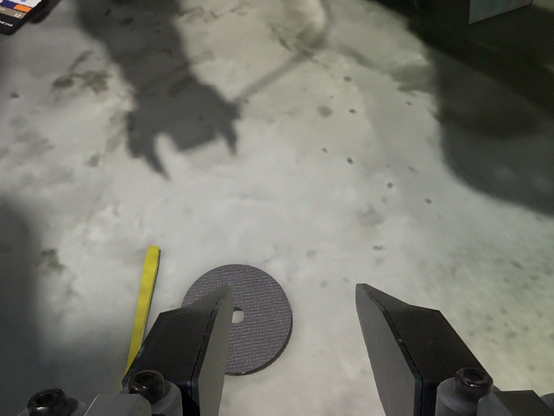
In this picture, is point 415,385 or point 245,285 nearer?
point 415,385

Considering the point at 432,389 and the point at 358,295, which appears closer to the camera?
the point at 432,389

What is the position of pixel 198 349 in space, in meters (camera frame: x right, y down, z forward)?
(-0.014, 0.026, 0.087)

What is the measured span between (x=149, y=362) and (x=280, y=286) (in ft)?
1.281

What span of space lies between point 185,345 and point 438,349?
0.046 meters

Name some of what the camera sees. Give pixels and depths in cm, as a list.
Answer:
- yellow brush (141,309): 45.2 cm

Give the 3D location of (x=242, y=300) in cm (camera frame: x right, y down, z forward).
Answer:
(-3.4, 8.9, 45.9)

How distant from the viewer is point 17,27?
0.639m

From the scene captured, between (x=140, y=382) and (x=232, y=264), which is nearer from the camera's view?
(x=140, y=382)

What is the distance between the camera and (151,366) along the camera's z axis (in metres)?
0.082

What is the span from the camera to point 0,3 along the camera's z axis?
0.654 meters

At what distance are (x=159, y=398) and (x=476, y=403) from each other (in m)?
0.046

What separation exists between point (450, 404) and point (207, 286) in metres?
0.409

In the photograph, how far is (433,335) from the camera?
91mm

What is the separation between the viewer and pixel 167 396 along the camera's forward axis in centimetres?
7.1

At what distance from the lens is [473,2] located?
72.9 centimetres

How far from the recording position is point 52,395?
0.068 metres

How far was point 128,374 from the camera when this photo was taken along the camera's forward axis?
3.13 inches
